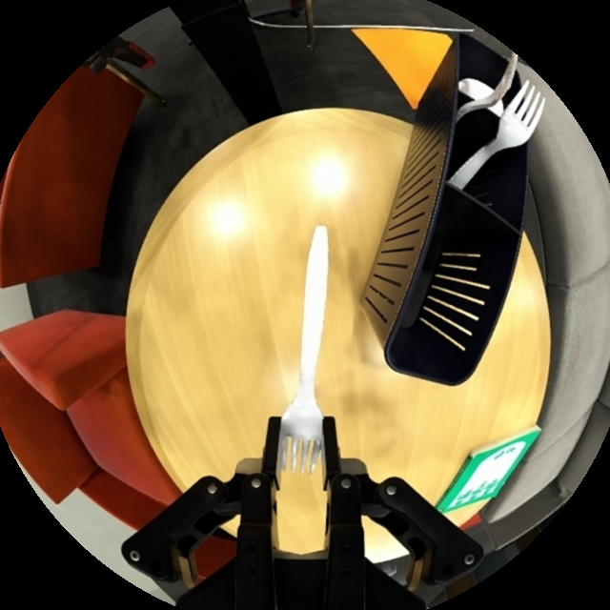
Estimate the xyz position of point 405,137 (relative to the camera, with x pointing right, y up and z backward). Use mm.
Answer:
(101, 168, -168)

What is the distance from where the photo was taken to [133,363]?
0.249m

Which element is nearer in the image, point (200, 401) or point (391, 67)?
point (200, 401)

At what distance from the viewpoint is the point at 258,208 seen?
0.196 m

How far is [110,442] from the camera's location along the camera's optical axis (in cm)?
48.2

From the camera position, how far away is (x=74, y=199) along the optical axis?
0.407m

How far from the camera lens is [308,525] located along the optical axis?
12.43 inches

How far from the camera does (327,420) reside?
10.8cm

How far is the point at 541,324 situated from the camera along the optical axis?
0.638 ft

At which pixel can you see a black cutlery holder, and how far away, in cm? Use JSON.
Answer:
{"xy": [404, 341], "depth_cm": 14.6}

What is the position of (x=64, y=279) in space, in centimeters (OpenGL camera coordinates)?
(-156.0, 16.4, -86.0)

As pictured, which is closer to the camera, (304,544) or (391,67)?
(304,544)

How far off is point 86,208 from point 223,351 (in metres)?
0.816

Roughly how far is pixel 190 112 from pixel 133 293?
0.958m

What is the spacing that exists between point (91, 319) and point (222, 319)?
78.9cm

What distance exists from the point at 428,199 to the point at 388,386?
0.197 metres

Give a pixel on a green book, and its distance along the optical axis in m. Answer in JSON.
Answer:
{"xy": [485, 464], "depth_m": 0.238}

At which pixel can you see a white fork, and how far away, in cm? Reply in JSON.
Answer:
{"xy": [306, 428], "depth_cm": 10.7}

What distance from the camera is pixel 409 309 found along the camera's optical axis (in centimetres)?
18.5

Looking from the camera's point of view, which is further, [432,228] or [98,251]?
[98,251]
